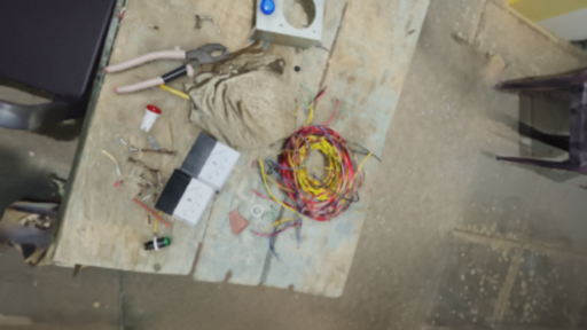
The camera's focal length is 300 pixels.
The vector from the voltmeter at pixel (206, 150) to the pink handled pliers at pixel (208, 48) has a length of 20 cm.
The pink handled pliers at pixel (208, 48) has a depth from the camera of 58 cm.
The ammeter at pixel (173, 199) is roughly 9 cm across.
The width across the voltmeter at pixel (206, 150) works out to 9 cm.
